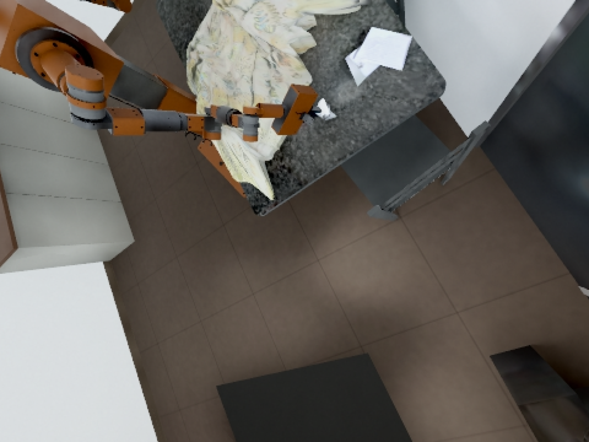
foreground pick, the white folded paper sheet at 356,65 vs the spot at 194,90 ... The white folded paper sheet at 356,65.
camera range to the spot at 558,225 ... 108.0 centimetres.
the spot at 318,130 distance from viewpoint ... 97.1 centimetres.
